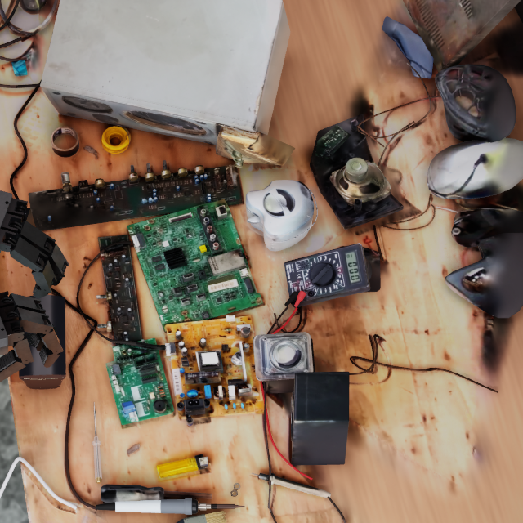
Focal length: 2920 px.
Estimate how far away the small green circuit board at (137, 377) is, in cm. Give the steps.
Actual size: about 12.3 cm
Edges: (128, 344), (148, 419)
Size in pixels = sqrt((148 - 128)^2 + (419 - 344)^2) = 78 px
Distance from the camera = focal length * actual size / size in pixels = 2920 * 12.3 / 78 = 460.5 cm
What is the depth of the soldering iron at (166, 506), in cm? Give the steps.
Actual size: about 21.7 cm
Edges: (95, 506), (242, 506)
Size in pixels = 242 - 95 = 147 px
Distance from the camera = focal length * actual size / size in pixels = 2920 * 21.7 / 147 = 431.0 cm
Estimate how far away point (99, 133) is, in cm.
462.3
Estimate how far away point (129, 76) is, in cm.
442.5
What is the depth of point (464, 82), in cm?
458.2
